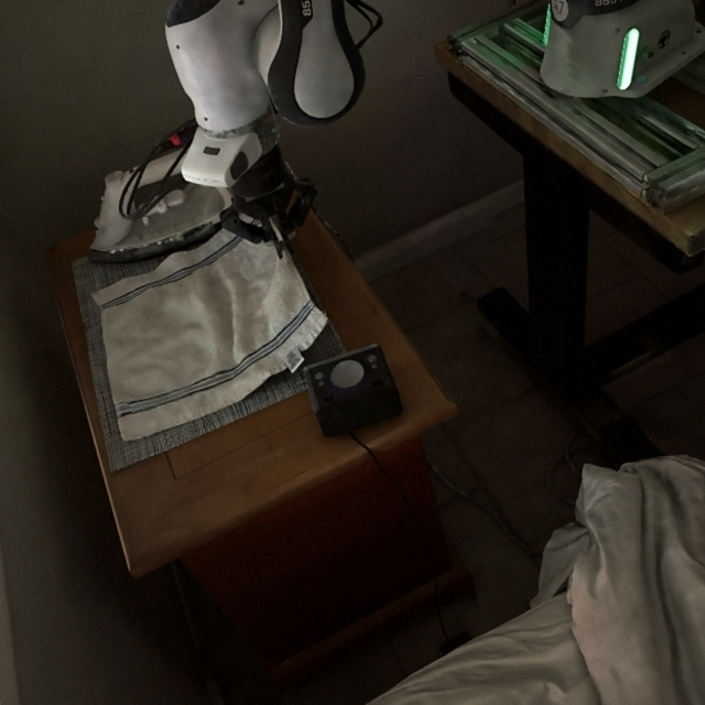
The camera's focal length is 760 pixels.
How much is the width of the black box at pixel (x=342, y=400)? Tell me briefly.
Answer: That'd be about 9.8 centimetres.
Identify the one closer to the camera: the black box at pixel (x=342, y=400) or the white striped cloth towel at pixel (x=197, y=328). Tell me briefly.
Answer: The nearer one is the black box.
